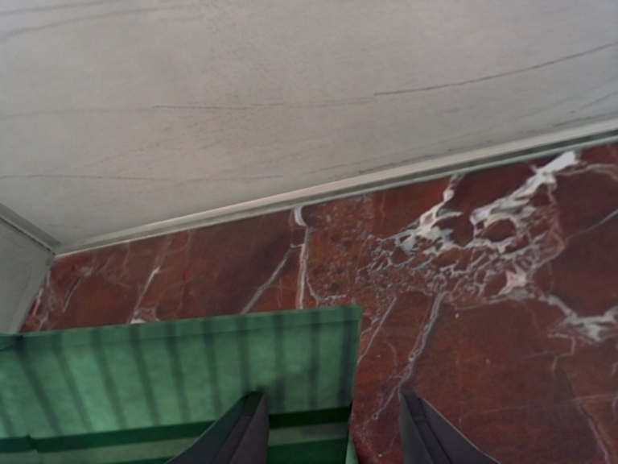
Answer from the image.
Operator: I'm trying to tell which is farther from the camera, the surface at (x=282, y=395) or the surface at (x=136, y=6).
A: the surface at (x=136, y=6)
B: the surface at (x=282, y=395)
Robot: A
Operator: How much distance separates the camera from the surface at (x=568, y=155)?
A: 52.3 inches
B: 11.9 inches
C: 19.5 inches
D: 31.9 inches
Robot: C
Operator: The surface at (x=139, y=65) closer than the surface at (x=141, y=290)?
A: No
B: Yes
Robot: B
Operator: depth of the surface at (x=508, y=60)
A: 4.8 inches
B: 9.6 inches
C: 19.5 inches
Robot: C
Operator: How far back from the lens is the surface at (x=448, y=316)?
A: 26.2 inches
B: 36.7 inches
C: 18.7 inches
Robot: C
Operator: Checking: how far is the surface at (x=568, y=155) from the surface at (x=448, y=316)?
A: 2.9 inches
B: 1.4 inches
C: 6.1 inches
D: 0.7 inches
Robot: C
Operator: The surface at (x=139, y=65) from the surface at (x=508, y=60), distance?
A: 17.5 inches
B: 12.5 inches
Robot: B
